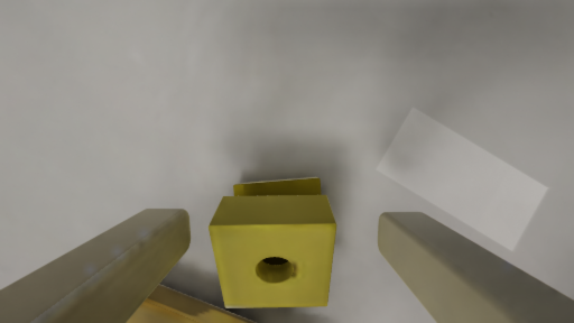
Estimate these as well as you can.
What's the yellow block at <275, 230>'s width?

The yellow block at <275, 230>: about 4.9 centimeters.

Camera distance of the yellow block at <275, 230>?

Roughly 8.0 centimeters.

